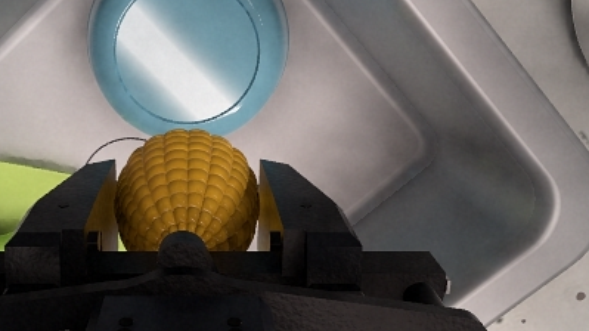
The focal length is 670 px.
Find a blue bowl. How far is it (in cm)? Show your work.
Position in the image: (145, 39)
Endpoints: (87, 36), (288, 36)
Size in the image = 288 - 87 = 201 px
Actual size ≈ 6.9 cm
Distance = focal length * actual size / size in the image = 670 * 6.9 / 201 = 23.0 cm
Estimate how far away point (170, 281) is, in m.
0.109
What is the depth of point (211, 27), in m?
0.224
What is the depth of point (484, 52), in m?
0.184
